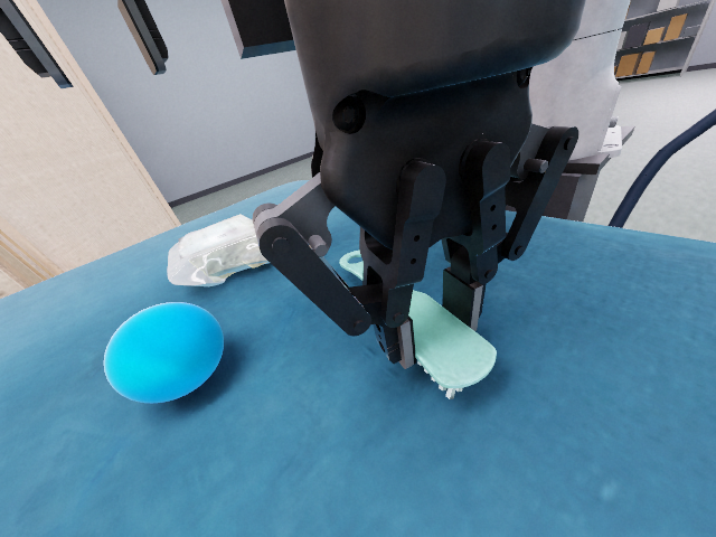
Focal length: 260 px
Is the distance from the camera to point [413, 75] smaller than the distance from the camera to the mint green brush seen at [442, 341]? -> yep
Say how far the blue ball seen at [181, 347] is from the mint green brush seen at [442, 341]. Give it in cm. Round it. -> about 15 cm
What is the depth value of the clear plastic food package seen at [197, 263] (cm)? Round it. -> about 27 cm
